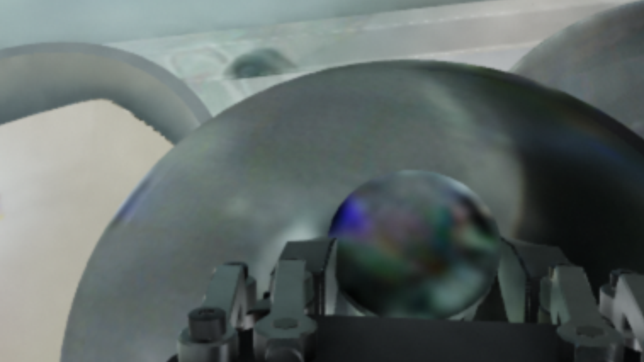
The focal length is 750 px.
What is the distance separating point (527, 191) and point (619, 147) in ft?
0.179

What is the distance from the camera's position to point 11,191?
47.4 cm

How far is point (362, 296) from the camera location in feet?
0.678

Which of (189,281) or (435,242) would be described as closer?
(435,242)

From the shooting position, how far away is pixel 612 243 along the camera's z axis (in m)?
0.254

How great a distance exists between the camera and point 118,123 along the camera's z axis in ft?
1.532

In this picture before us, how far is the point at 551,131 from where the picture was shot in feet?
0.951

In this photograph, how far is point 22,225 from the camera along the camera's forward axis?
1.517 ft

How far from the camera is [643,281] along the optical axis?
0.149 meters

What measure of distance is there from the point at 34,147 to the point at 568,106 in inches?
12.91

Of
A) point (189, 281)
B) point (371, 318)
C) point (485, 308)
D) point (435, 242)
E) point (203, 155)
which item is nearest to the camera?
point (371, 318)

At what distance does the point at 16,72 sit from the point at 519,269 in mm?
375

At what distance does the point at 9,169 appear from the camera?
1.558ft

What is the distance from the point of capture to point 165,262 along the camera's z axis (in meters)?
0.269

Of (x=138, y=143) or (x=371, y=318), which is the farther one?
(x=138, y=143)

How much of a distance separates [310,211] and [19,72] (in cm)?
28.0

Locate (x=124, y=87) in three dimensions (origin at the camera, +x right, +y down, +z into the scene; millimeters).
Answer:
(-121, -58, 466)

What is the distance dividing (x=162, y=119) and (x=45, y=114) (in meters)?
0.071

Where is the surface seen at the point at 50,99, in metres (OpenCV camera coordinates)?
(-0.174, -0.052, 0.489)

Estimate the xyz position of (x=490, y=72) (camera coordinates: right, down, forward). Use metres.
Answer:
(0.073, -0.047, 0.322)

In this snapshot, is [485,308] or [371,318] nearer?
[371,318]

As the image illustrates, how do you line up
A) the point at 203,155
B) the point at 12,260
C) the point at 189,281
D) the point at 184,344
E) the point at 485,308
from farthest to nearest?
1. the point at 12,260
2. the point at 203,155
3. the point at 189,281
4. the point at 485,308
5. the point at 184,344

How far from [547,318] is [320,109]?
15.8 cm
